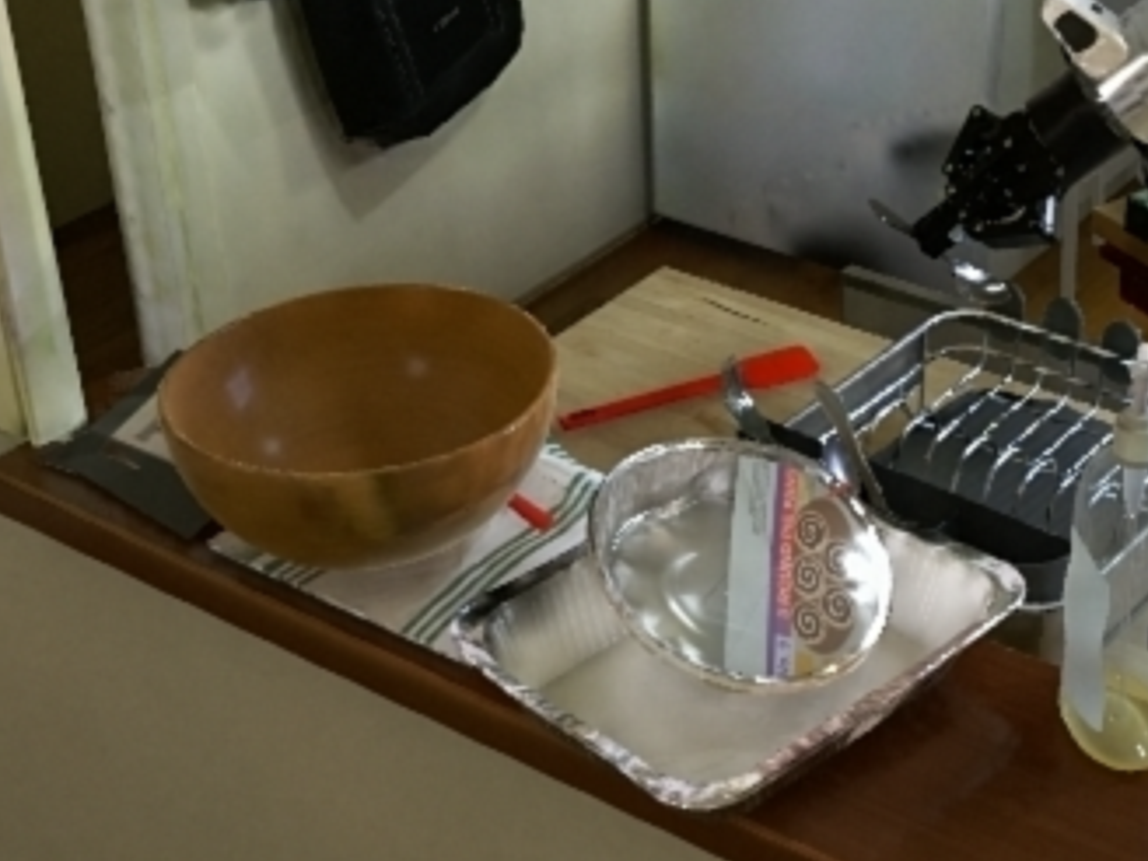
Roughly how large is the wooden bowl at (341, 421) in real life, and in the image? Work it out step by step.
Actual span ~ 26.1 cm
Opposite edges: (161, 427), (548, 427)
Span in pixels = 548 - 161 = 387 px
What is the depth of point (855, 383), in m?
1.947
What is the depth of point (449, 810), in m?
1.632
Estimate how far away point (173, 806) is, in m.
1.856
